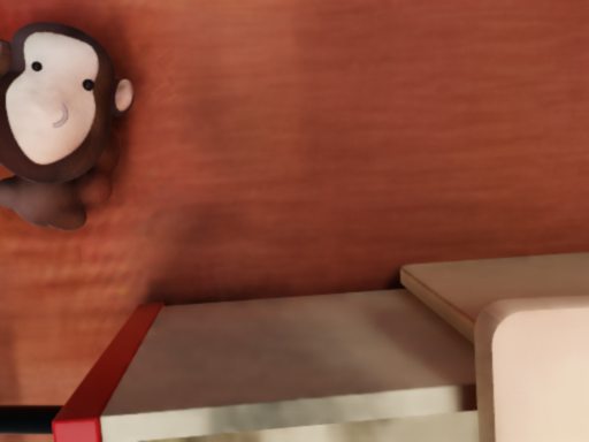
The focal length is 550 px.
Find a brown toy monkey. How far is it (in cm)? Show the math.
Pixel: (68, 172)
Edges: (66, 25), (66, 229)
Size in the image = 229 - 25 = 204 px
Physical size ≈ 6.1 cm
Distance from the camera = focal length × physical size / size in the image = 550 × 6.1 / 204 = 16.4 cm
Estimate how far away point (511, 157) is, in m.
0.20
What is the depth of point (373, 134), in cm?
19.3
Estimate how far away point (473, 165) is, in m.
0.20
